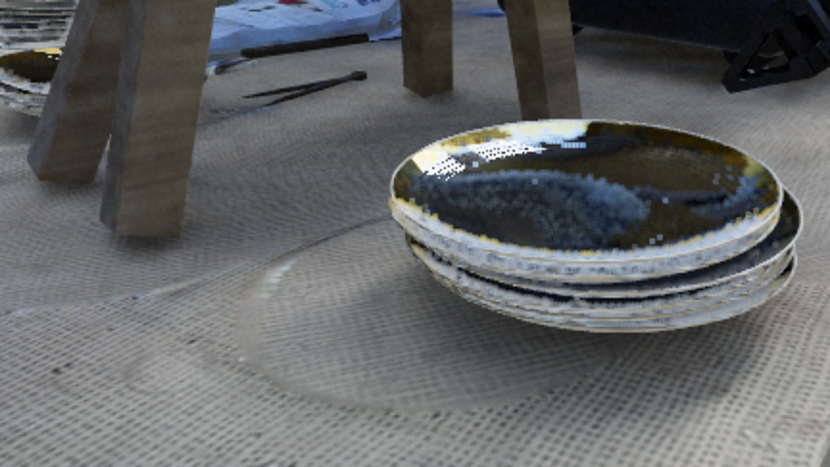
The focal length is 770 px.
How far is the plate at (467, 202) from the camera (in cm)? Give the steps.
Physical size ~ 20.6 cm
Edge pixels: (390, 193), (783, 193)
Apparent size = 783 - 390 = 393 px
Depth = focal length * physical size / apparent size = 770 * 20.6 / 393 = 40.4 cm
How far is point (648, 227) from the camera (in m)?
0.412
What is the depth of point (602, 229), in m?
0.415
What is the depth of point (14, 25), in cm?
94.6
